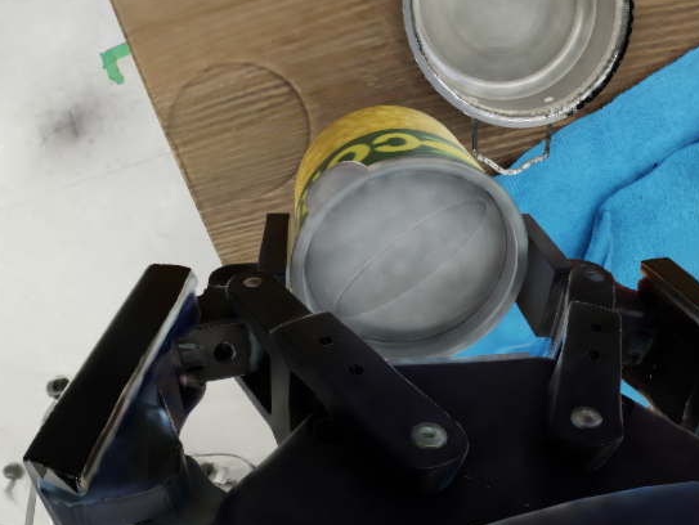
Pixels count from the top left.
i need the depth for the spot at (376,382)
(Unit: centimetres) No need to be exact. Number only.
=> 8
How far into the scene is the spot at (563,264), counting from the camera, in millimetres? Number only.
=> 136
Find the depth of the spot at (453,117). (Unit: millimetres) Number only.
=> 243
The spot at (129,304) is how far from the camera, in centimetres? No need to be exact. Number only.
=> 10
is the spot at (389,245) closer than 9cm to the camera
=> no
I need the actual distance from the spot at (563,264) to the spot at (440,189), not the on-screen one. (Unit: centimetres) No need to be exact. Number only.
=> 4
